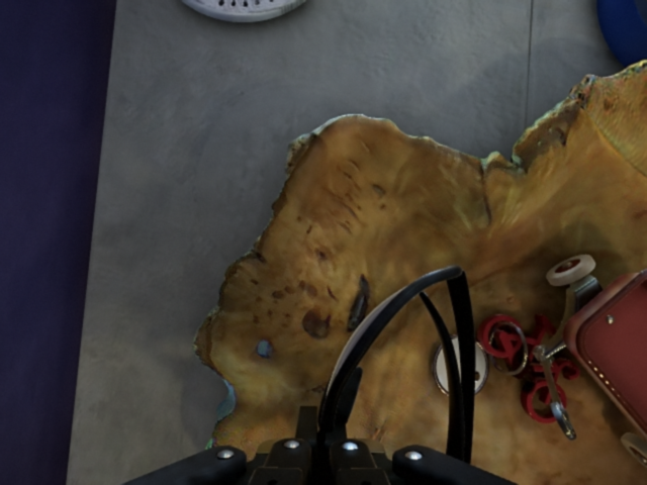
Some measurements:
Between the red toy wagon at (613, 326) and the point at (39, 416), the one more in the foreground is the red toy wagon at (613, 326).
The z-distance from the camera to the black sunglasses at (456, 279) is 6.6 inches.
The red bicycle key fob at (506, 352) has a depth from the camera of 8.0 inches.
